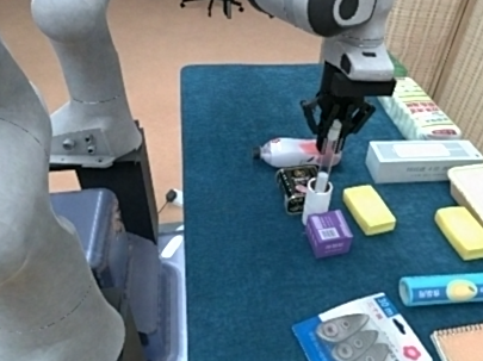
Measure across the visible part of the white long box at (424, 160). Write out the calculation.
Physical size: about 9.8 cm
Opposite edges: (424, 140), (425, 180)
Size in the image = sqrt((425 - 424)^2 + (180 - 140)^2) = 40 px
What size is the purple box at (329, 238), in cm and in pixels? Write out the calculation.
Physical size: about 8.1 cm
Opposite edges: (324, 212), (333, 254)
Size in the image = sqrt((333 - 324)^2 + (254 - 212)^2) = 43 px
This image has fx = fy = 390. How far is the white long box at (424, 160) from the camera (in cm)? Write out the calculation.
Distance = focal length * physical size / size in the image = 390 * 9.8 / 40 = 95.6 cm
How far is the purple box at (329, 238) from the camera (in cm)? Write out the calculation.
Distance = focal length * physical size / size in the image = 390 * 8.1 / 43 = 73.5 cm
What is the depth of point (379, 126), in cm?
111.4
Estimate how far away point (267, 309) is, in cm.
63.9
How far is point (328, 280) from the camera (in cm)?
69.3
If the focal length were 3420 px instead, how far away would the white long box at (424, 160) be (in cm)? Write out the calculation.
Distance = focal length * physical size / size in the image = 3420 * 9.8 / 40 = 837.9 cm
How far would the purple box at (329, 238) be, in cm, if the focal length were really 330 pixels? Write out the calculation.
Distance = focal length * physical size / size in the image = 330 * 8.1 / 43 = 62.2 cm
